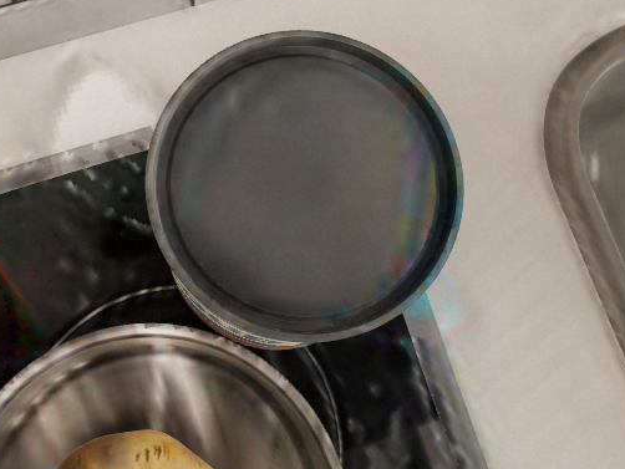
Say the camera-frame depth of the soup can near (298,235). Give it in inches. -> 6.8 in.
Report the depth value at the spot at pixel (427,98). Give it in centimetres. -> 17.6 cm.
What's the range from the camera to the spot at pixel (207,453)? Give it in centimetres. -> 24.0 cm.
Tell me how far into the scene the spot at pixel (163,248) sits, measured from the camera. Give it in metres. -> 0.165 m.
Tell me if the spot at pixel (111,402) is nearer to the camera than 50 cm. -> Yes.
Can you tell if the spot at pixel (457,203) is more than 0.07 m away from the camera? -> Yes.
